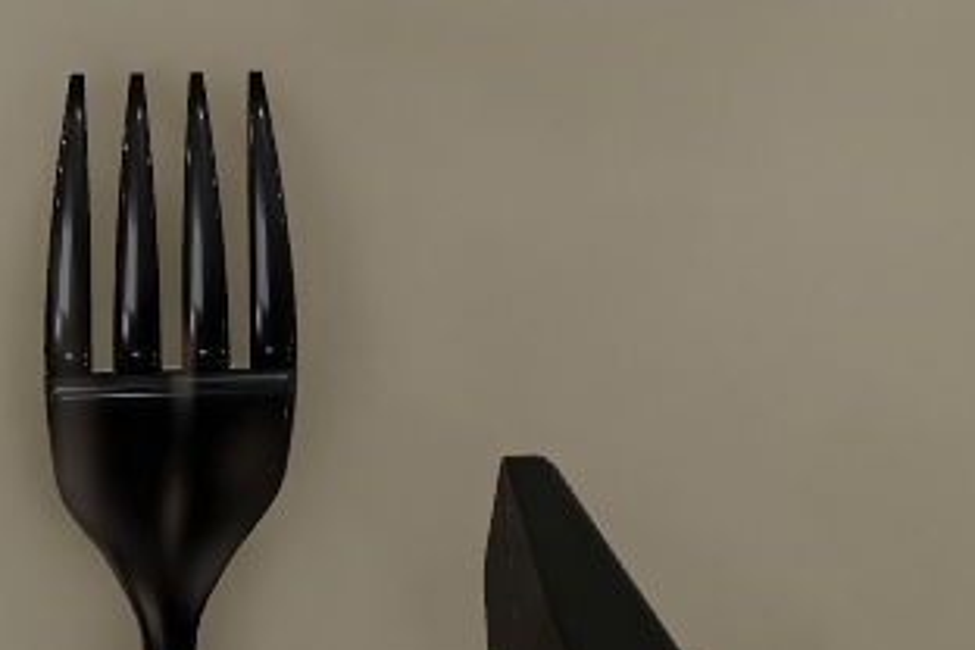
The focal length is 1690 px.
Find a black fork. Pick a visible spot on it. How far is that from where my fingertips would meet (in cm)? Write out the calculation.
Where the fingertips would meet: at (186, 506), depth ≈ 11.9 cm
Black fork: at (207, 464), depth ≈ 16.1 cm
Forward = object depth − fingertip depth = 16.1 − 11.9 = 4.2 cm
Right of the fingertips ≈ 0.1 cm
Down from the fingertips ≈ 0.3 cm
Distance = √(forward² + right² + down²) = √(4.2² + 0.1² + 0.3²) = 4.2 cm
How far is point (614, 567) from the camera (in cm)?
10.1
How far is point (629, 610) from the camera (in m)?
0.097
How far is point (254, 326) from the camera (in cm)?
15.5
